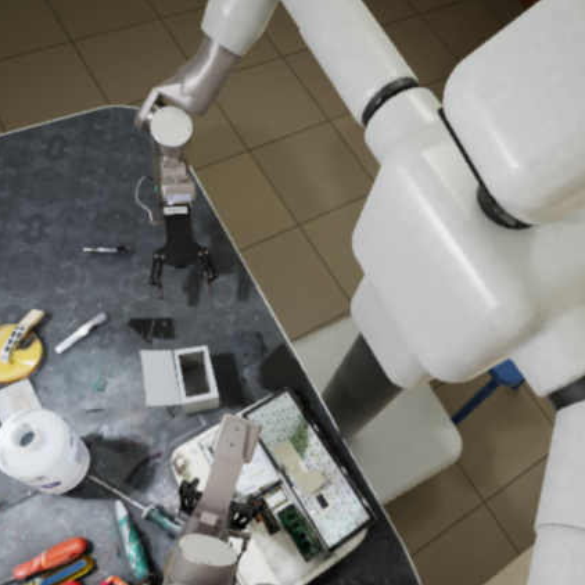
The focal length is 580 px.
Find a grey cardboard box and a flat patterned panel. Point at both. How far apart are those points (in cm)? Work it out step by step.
Grey cardboard box: at (190, 362), depth ≈ 97.1 cm
Flat patterned panel: at (337, 517), depth ≈ 90.2 cm
Gap across the image ≈ 34.1 cm
Depth gap = 97.1 - 90.2 = 6.9 cm
Total distance = √(gap across the image² + depth gap²) = √(34.1² + 6.9²) = 34.8 cm
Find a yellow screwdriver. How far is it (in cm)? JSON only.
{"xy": [79, 569], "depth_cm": 82.0}
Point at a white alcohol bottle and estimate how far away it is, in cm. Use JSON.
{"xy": [60, 452], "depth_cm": 72.8}
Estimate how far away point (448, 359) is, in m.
0.674
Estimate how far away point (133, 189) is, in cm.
111.6
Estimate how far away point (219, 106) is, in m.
2.187
